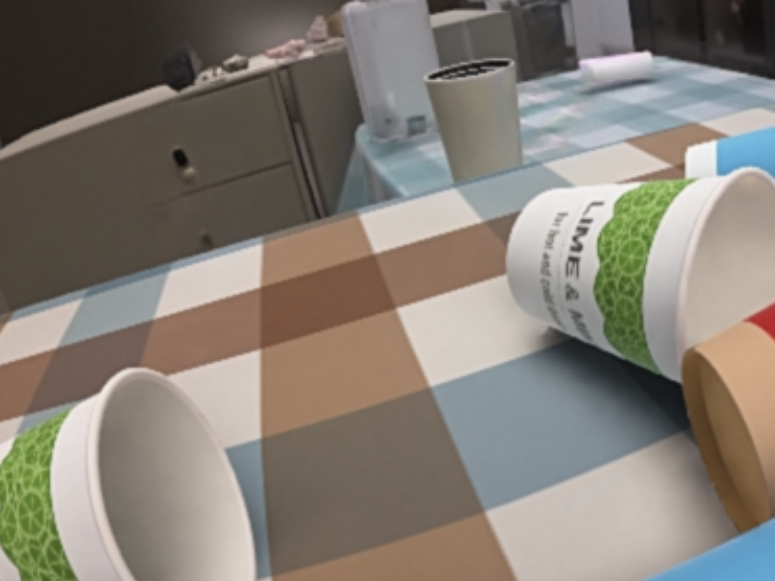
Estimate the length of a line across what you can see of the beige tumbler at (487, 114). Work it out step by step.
True span ≈ 7.0 cm
Endpoints: (438, 128), (517, 107)
Span in the image = √((517 − 438)² + (128 − 107)²) = 82 px
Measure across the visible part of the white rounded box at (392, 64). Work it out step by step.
True span ≈ 11.7 cm
Endpoints: (353, 74), (436, 55)
Span in the image = √((436 − 353)² + (74 − 55)²) = 85 px
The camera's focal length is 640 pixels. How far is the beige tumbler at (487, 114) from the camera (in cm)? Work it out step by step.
Depth = focal length × true span / span in the image = 640 × 7.0 / 82 = 54.6 cm
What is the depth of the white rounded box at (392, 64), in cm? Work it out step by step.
Depth = focal length × true span / span in the image = 640 × 11.7 / 85 = 88.1 cm
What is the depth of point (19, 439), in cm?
12.3
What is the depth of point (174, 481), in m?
0.165
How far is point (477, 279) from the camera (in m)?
0.291
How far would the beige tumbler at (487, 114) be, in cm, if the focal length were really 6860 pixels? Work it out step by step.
Depth = focal length × true span / span in the image = 6860 × 7.0 / 82 = 585.6 cm
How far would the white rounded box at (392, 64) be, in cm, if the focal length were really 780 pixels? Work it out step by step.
Depth = focal length × true span / span in the image = 780 × 11.7 / 85 = 107.4 cm
